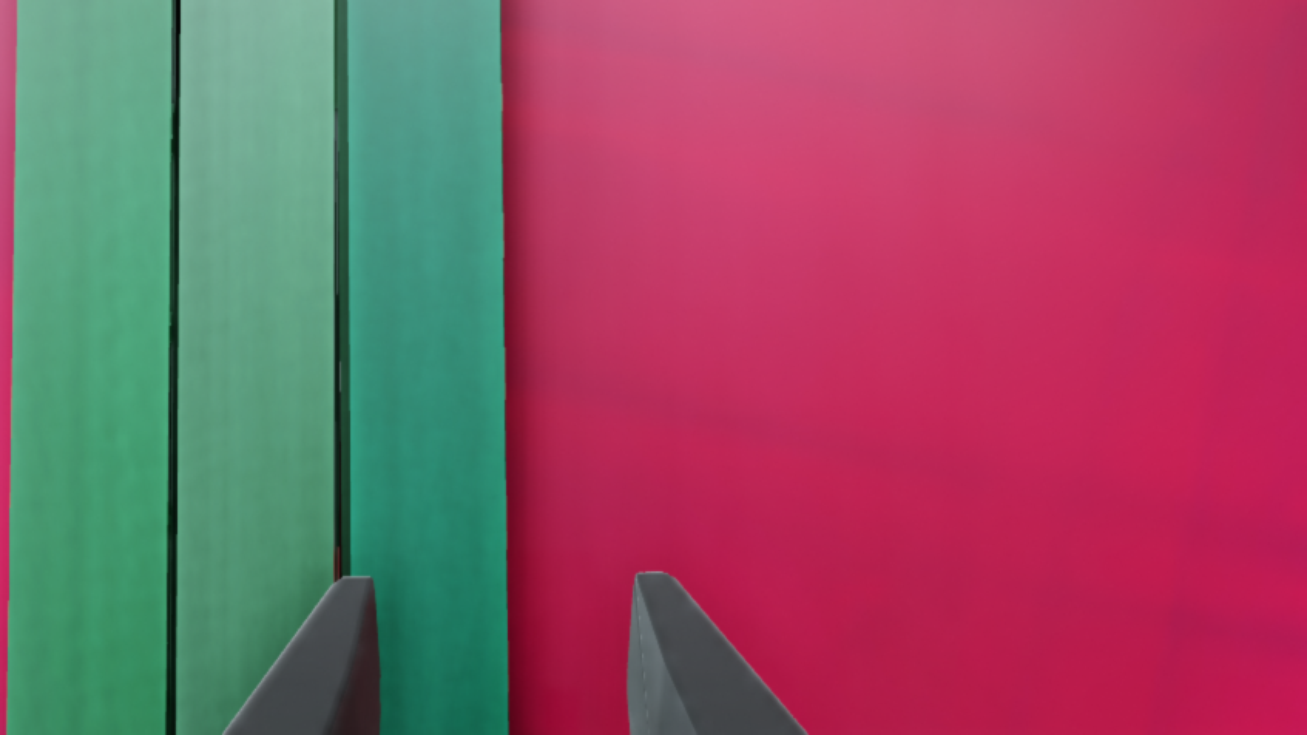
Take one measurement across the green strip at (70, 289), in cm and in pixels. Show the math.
Real span ≈ 1.6 cm
Opposite edges: (13, 289), (170, 290)
Apparent span = sqrt((170 - 13)^2 + (290 - 289)^2) = 157 px
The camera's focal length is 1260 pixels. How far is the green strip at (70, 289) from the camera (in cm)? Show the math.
Depth = focal length * real span / apparent span = 1260 * 1.6 / 157 = 12.8 cm
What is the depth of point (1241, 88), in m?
0.14
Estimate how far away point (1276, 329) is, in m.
0.14
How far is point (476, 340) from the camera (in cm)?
12.8
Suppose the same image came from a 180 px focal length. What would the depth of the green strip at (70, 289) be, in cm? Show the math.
Depth = focal length * real span / apparent span = 180 * 1.6 / 157 = 1.8 cm
